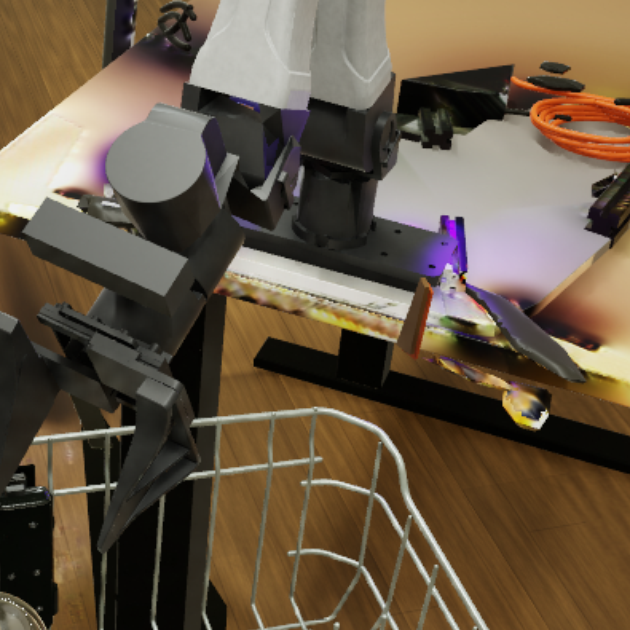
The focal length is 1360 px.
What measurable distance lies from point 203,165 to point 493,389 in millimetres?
1657

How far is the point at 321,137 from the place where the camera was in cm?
102.5

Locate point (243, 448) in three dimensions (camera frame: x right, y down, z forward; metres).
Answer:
(-0.114, 0.212, 2.147)

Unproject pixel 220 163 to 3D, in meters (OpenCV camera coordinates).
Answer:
(-0.055, -0.089, 0.799)

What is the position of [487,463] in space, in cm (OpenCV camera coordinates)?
(27.6, 23.8, 218.1)

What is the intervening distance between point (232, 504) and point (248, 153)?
4.147 feet

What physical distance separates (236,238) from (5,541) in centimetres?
28.4

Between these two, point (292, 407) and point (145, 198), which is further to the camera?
point (292, 407)

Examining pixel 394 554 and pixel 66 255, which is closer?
pixel 66 255

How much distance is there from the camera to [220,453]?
2.131 meters

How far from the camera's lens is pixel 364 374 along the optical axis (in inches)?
88.78

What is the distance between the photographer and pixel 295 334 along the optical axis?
95.61 inches

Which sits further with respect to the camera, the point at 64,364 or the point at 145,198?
the point at 64,364

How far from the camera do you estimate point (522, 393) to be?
1.049 meters

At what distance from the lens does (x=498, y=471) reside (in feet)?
7.109

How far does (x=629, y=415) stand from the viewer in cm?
232.8

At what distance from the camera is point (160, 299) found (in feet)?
2.344

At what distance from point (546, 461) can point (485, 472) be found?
111 mm

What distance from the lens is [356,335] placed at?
7.287 feet

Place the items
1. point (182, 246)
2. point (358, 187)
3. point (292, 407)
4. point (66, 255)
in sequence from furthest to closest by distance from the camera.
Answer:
point (292, 407) > point (358, 187) > point (182, 246) > point (66, 255)

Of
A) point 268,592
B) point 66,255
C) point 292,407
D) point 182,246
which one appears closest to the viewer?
point 66,255

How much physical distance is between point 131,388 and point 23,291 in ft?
5.688

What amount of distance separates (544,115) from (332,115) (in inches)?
15.81
